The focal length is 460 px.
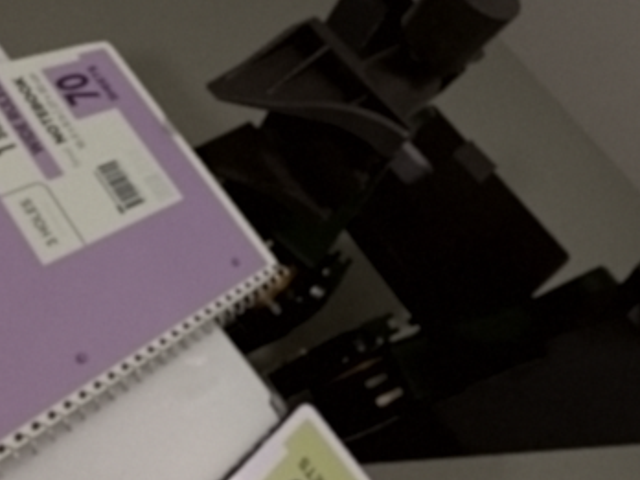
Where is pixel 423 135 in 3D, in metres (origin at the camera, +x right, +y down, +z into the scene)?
(0.185, -0.209, 1.001)

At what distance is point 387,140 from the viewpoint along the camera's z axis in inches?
11.71

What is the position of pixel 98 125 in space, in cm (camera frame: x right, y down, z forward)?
(-14.0, -7.2, 26.6)

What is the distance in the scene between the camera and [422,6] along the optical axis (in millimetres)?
343

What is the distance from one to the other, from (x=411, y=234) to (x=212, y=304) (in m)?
0.62

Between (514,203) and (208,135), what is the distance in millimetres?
776

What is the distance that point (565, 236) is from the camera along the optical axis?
1.97m

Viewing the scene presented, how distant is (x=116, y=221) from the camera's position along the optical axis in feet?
0.80

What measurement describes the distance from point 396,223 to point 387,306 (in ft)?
3.27

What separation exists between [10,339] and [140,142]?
0.14 metres

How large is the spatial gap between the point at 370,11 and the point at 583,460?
1.38 m

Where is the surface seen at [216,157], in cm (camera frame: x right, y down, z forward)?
(-8.0, -6.2, 33.7)

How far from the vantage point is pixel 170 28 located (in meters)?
1.43

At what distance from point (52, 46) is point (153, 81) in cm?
29.2

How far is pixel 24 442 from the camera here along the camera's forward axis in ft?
0.57

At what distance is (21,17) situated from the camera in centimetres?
114.3

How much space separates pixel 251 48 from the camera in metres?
1.58

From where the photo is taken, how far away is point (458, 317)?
2.625ft
